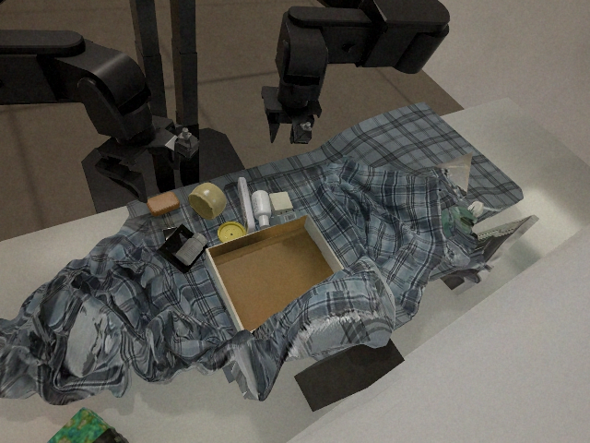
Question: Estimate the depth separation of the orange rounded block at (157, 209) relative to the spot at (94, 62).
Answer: 0.293 m

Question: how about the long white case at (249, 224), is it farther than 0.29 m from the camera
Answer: yes

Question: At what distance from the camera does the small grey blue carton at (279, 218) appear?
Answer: 0.720 m

